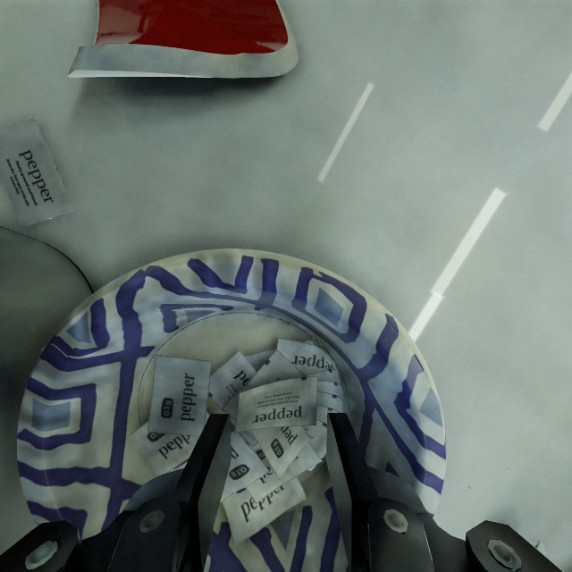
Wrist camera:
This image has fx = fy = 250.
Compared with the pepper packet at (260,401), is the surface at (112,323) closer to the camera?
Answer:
Yes
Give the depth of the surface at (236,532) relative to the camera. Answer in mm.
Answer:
114 millimeters
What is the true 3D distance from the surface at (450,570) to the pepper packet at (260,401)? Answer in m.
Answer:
0.072 meters
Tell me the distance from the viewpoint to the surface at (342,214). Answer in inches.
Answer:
4.4 inches
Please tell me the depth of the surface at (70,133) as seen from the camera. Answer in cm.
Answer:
10.4 centimeters
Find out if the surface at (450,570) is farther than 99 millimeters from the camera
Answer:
No
